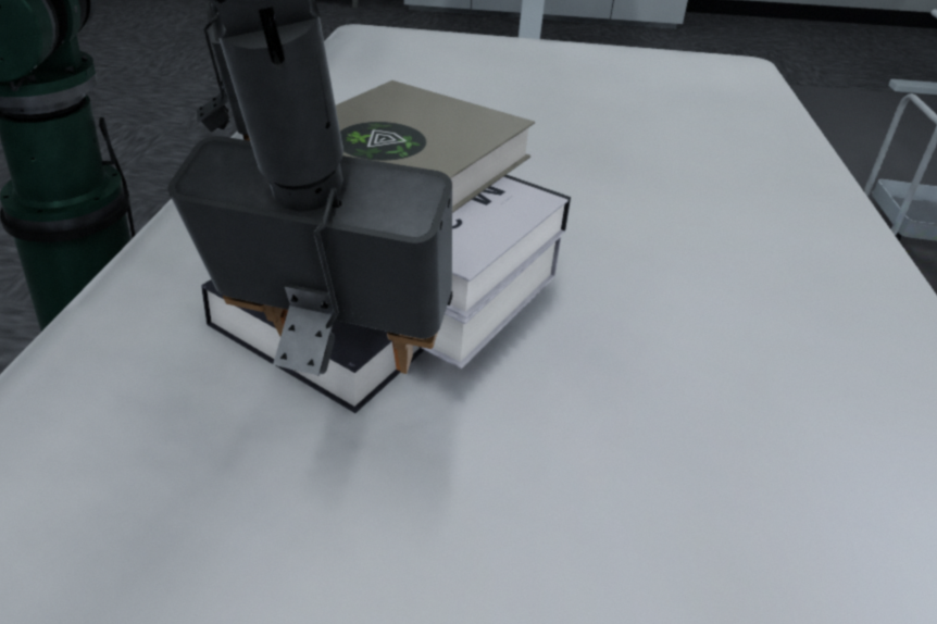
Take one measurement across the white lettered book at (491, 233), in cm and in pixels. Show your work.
Actual size ≈ 6.9 cm
Opposite edges: (465, 203), (522, 269)
Size in pixels = √((522 - 465)² + (269 - 203)²) = 87 px
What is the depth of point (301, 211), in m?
0.361
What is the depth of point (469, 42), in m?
1.363
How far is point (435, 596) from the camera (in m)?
0.438
